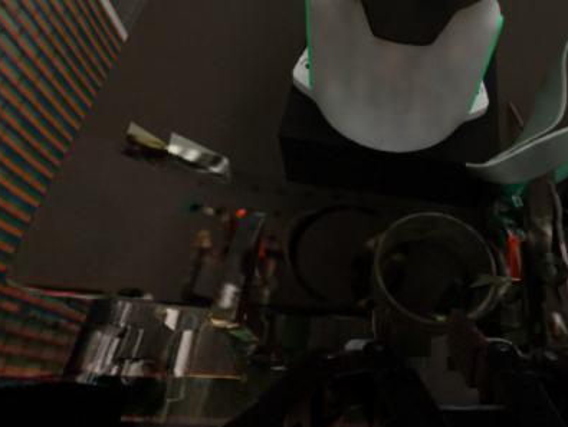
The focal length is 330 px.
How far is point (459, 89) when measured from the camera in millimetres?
264

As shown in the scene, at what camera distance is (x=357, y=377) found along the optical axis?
0.334 ft

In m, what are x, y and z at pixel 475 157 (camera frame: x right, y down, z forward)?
(0.178, -0.049, 0.276)

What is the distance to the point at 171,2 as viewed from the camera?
0.561m

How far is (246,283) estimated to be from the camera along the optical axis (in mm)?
246

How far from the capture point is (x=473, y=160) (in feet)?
0.900

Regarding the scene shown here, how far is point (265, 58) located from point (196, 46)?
85mm

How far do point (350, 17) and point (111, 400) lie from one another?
904 millimetres

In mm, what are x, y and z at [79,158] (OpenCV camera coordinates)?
(-182, -41, 418)

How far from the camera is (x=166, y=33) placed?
52.3 centimetres

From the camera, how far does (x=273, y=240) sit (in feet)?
1.084

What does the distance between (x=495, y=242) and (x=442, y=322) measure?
5.25 inches

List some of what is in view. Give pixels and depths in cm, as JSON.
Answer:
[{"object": "short open cylinder", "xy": [446, 233], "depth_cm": 28.0}]

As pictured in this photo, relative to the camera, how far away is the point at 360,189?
1.128 feet

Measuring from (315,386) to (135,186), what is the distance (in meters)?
0.333
